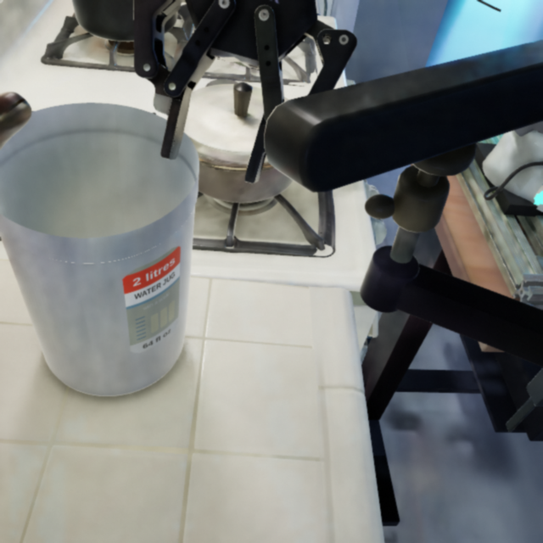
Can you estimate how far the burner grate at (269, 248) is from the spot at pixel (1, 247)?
approx. 294 millimeters
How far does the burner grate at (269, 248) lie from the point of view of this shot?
approx. 598 millimeters
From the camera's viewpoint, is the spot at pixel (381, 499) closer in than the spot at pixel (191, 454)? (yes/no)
no
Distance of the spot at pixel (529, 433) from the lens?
approx. 1267 millimeters
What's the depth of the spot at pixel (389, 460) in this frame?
approx. 1414 millimeters
